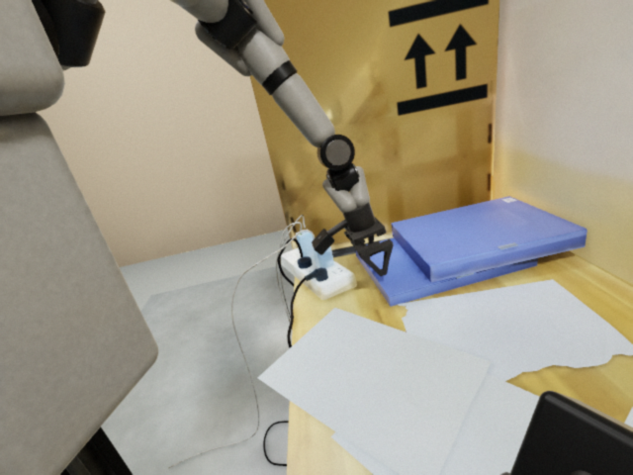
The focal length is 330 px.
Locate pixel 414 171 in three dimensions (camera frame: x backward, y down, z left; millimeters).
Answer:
(-879, -174, -261)

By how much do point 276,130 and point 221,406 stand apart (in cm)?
116.2

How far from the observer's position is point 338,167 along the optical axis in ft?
1.990

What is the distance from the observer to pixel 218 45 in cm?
53.3

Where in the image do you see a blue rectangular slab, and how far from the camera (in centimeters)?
(506, 235), 68.5 centimeters

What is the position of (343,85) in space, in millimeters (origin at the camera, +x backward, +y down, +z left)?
(-803, -368, -66)

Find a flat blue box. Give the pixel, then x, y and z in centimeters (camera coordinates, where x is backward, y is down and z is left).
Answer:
[393, 287], at (-66.6, 10.0, -15.4)

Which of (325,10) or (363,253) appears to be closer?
(363,253)

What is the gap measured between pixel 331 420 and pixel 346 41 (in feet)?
2.535

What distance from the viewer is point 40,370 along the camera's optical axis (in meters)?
0.261

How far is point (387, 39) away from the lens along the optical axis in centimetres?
76.0

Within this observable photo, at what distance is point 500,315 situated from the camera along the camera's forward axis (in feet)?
1.865

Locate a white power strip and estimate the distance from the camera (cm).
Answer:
(347, 279), 72.3 cm

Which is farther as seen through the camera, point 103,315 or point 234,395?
point 234,395

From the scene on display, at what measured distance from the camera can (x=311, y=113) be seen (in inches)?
22.70

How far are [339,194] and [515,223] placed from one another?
40.1cm

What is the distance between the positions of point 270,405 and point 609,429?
4.676 ft

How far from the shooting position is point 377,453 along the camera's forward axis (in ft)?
1.311

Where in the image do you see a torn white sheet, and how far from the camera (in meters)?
(525, 324), 0.539 meters

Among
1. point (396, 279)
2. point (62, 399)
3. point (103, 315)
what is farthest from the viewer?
point (396, 279)

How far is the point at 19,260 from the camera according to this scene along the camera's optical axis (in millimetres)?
253
